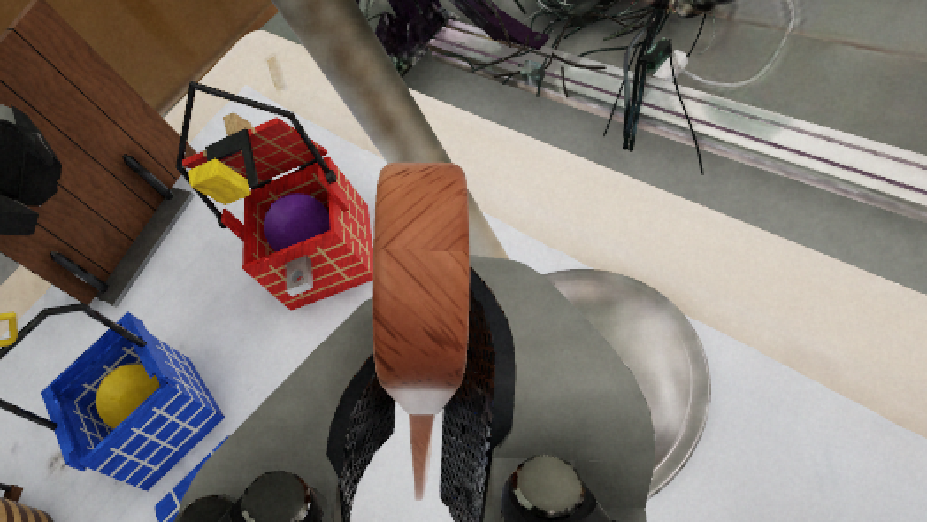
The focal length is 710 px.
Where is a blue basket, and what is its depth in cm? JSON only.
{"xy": [172, 429], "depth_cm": 46.7}
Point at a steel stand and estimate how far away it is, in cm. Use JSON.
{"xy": [344, 53], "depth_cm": 19.5}
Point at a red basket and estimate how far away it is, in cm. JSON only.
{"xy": [280, 276], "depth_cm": 48.1}
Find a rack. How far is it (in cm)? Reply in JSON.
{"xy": [161, 218], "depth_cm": 63.2}
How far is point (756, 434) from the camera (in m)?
0.344
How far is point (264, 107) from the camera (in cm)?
42.5
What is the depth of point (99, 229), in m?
0.604
